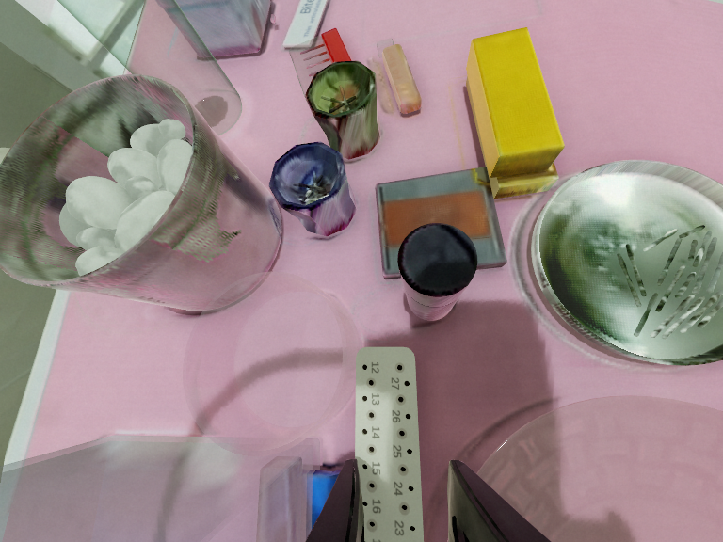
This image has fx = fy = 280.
> Move the jaws to point at the round metal dish seen at (664, 203): how far each way?
Right by 10.6 cm; up by 8.0 cm
> Move the jaws to point at the yellow box seen at (522, 126): how far each way?
Right by 4.8 cm; up by 10.8 cm
> Move the jaws to point at the clear short cylinder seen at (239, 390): how far each way?
Left by 6.2 cm; up by 0.4 cm
> Move the jaws to point at the point at (85, 190): how far each way?
Left by 10.5 cm; up by 8.4 cm
> Move the jaws to point at the point at (50, 199): how far each way?
Left by 13.0 cm; up by 8.2 cm
> Move the jaws to point at the point at (79, 208): how far each way?
Left by 10.7 cm; up by 7.8 cm
> How far off is the round metal dish seen at (664, 203) from whoever took this picture?
Approx. 11.0 cm
